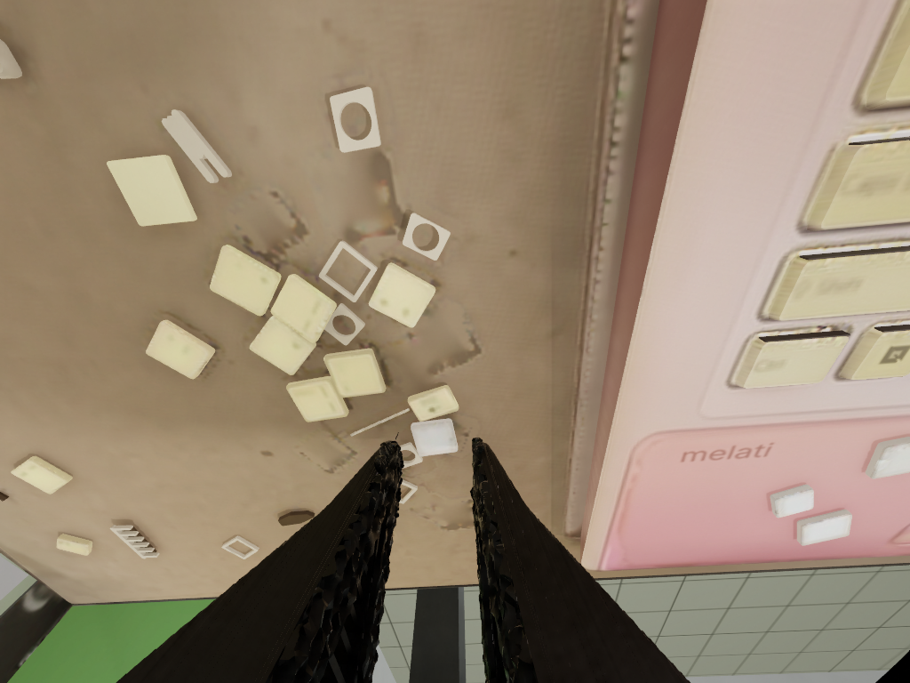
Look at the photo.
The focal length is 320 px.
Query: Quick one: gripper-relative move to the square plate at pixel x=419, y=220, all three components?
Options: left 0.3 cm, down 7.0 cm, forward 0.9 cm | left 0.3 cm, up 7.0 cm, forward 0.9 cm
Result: left 0.3 cm, up 7.0 cm, forward 0.9 cm
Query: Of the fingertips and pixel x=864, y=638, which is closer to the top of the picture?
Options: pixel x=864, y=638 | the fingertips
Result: the fingertips
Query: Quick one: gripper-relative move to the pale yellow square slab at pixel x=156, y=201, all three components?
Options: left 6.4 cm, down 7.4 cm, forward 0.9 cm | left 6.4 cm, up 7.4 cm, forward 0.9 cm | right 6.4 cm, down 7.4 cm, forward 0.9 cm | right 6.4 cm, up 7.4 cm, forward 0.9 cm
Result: left 6.4 cm, up 7.4 cm, forward 0.9 cm
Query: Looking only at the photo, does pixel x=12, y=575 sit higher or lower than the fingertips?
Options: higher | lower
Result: lower
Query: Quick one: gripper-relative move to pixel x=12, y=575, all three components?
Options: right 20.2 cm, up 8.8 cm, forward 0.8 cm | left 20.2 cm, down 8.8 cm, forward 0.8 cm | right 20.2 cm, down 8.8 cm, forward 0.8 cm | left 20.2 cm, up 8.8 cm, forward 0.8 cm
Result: left 20.2 cm, down 8.8 cm, forward 0.8 cm
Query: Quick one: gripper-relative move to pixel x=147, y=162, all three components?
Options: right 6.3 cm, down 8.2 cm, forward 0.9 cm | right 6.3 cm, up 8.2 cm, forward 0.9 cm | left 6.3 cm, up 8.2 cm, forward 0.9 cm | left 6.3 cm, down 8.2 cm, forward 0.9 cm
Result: left 6.3 cm, up 8.2 cm, forward 0.9 cm
